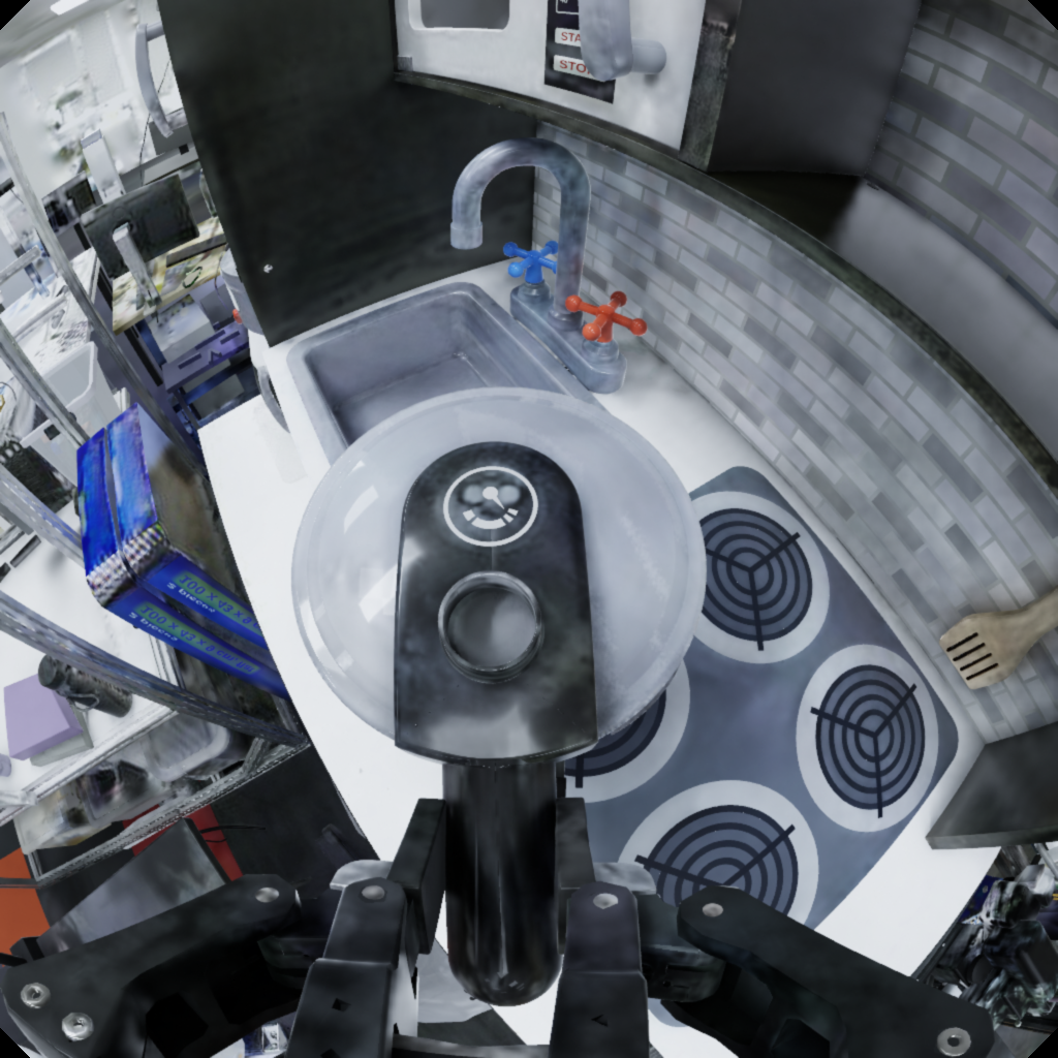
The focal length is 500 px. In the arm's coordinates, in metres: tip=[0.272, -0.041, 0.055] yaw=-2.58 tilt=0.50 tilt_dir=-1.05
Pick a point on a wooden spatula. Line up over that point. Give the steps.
Wooden spatula: pixel (1012, 644)
Where the gripper would land: (505, 823)
Gap right in the picture ≈ 0.276 m
Gap up in the picture ≈ 0.046 m
Picture right, in the arm's axes = (cos(yaw), sin(yaw)) = (cos(-2.58), sin(-2.58)) = (-0.846, -0.533)
Picture up, in the arm's axes = (-sin(yaw), cos(yaw)) = (0.533, -0.846)
Move = gap right * picture right + gap up * picture up = 0.276 * (-0.846, -0.533) + 0.046 * (0.533, -0.846) = (-0.209, -0.186) m
New position = tip + move = (0.272, -0.041) + (-0.209, -0.186) = (0.063, -0.227) m
Length of the move = sqrt((-0.209)^2 + (-0.186)^2) = 0.280 m
Lined up before moving (within 0.02 m)? 0.280 >= 0.02, so no
